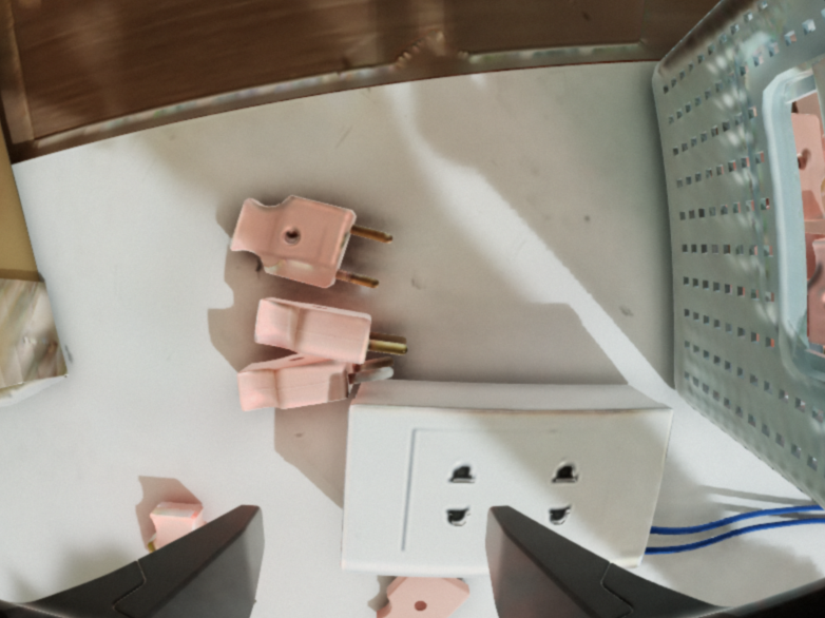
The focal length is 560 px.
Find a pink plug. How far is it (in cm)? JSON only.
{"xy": [320, 323], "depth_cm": 19.6}
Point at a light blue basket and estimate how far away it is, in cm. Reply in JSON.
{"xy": [790, 388], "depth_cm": 12.8}
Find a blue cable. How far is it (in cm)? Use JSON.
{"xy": [660, 548], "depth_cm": 19.6}
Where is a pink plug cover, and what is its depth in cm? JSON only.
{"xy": [399, 614], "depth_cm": 22.3}
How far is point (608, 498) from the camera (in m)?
0.183
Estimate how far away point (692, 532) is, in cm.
20.0
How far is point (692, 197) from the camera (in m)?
0.193
